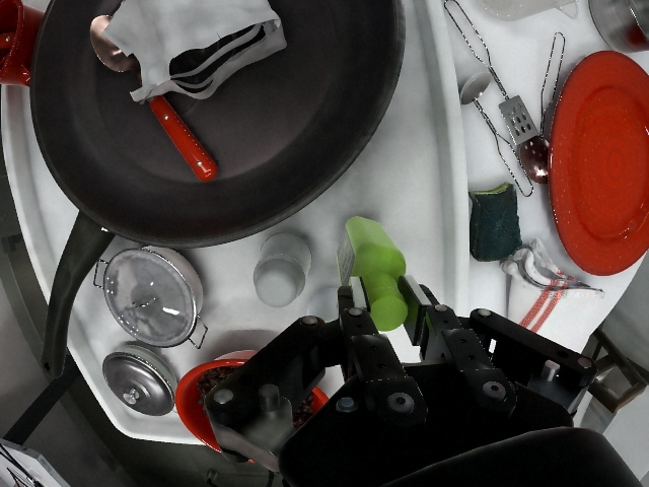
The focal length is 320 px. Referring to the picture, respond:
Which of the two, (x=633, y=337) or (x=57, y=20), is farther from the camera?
(x=633, y=337)

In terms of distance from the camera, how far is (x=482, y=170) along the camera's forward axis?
260mm

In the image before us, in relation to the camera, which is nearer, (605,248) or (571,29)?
(571,29)

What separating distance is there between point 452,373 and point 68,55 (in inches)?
14.50

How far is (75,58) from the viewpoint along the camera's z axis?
201 mm

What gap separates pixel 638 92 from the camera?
212 millimetres

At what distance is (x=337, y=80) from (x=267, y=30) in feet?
0.226

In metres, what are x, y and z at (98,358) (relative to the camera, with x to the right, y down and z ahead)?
(-0.290, 0.148, 0.320)

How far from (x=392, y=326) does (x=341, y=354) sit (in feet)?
0.136

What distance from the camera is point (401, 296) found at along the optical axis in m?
0.149

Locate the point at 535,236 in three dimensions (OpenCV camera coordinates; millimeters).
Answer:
(218, -7, 279)

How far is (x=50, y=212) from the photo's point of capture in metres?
0.263

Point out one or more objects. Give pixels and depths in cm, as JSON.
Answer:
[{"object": "towel", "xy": [185, 22], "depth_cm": 16.4}, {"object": "red handled utensil", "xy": [179, 129], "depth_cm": 22.9}, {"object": "pot", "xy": [188, 272], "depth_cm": 26.5}, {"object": "grey cylindrical shaker", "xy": [280, 274], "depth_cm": 20.9}, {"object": "round lidded container", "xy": [145, 308], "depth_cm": 25.4}]

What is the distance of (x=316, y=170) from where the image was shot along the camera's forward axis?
222 mm

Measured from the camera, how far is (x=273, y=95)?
0.233 m

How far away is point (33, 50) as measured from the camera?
0.160 meters

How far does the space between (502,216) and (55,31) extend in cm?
44.4

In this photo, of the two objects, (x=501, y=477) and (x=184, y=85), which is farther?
(x=184, y=85)
